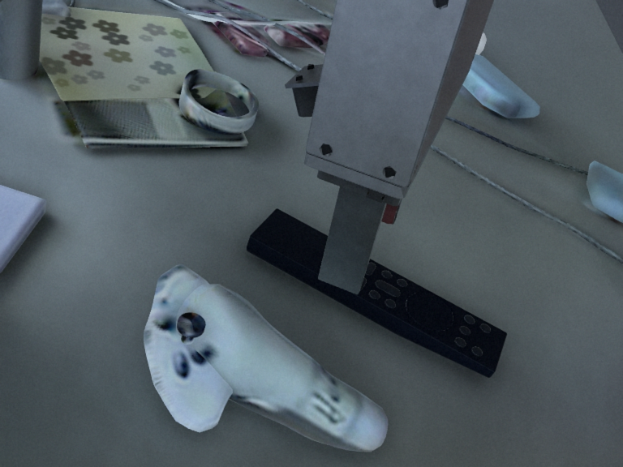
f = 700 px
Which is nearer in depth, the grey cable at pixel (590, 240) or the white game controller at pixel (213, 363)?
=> the white game controller
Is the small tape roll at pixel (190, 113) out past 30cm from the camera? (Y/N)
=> Y
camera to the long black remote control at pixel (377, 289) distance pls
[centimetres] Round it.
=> approximately 43cm
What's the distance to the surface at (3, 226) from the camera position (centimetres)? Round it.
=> approximately 39cm
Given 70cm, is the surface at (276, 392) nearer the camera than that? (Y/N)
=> Y
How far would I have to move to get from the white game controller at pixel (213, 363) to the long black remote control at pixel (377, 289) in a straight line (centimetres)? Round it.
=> approximately 13cm
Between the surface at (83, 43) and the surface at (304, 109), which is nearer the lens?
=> the surface at (304, 109)
